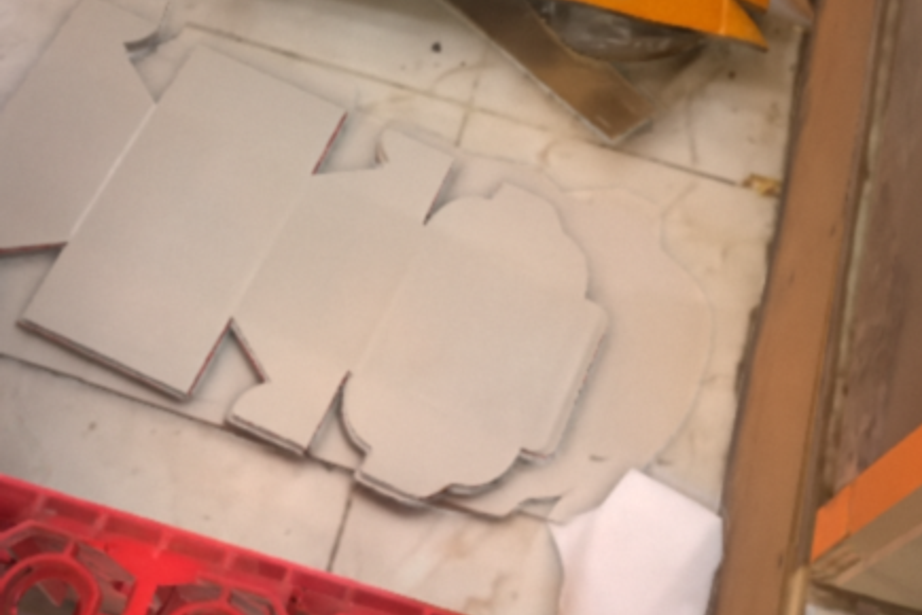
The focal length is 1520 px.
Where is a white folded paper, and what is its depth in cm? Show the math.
Position in the image: (660, 582)
Endpoints: (564, 574), (709, 588)
Apparent size = sqrt((709 - 564)**2 + (588 - 574)**2) = 146 px
Physical size ~ 8.2 cm
Distance from the camera = focal length * physical size / apparent size = 1520 * 8.2 / 146 = 85.4 cm
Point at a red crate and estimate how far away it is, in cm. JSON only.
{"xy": [123, 563], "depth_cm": 63.2}
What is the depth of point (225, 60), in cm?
96.9
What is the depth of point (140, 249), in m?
0.901
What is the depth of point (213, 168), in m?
0.933
